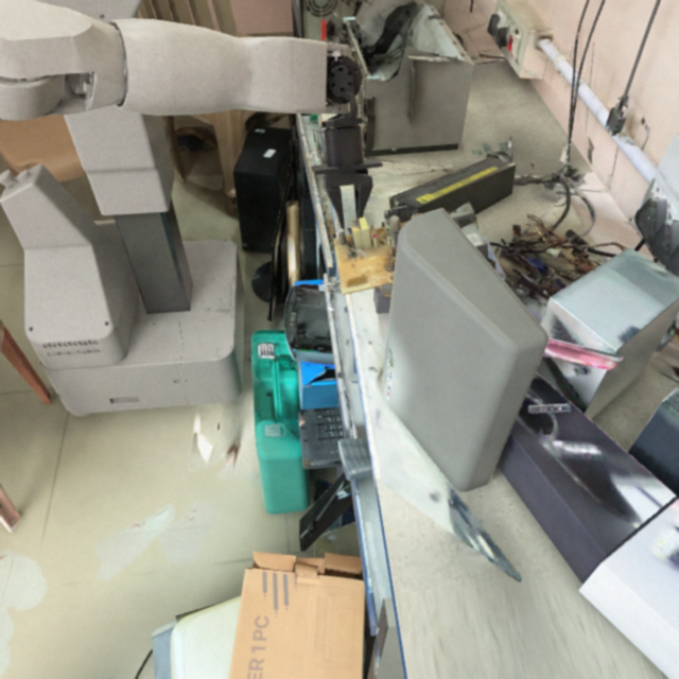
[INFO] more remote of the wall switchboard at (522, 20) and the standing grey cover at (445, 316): the wall switchboard
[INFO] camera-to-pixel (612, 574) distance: 53 cm
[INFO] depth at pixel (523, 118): 122 cm
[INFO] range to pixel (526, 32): 121 cm
